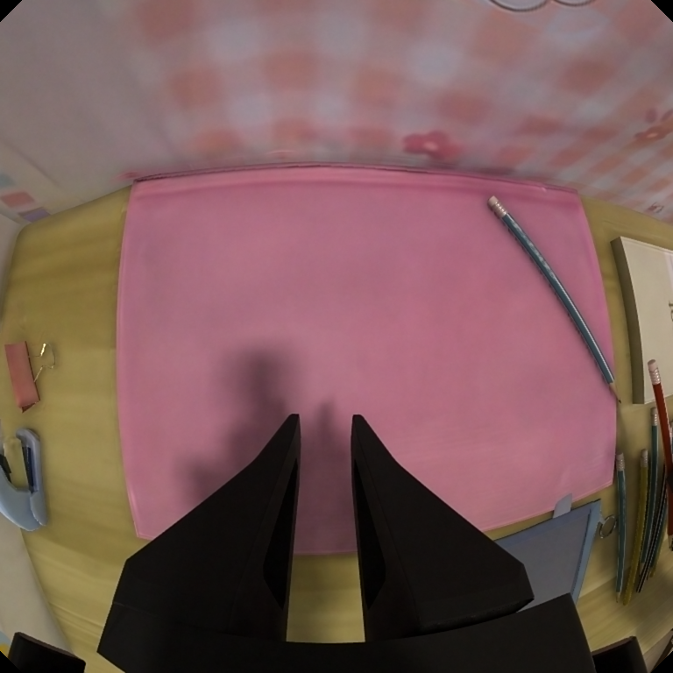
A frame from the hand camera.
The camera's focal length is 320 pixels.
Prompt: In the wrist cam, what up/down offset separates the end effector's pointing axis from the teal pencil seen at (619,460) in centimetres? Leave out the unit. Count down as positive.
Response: 8.0

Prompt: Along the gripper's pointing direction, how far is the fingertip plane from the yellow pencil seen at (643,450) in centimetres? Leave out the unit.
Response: 1.3

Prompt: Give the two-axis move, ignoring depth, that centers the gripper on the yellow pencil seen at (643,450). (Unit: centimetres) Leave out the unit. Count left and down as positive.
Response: [-25.8, 8.2]

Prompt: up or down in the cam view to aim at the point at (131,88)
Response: up

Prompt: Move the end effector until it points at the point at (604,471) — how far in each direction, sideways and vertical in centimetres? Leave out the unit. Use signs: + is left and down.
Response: [-20.3, 8.6]

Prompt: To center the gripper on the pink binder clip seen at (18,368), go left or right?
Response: left

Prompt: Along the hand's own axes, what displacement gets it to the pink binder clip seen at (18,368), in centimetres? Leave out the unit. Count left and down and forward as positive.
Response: [23.1, 1.4, 4.5]

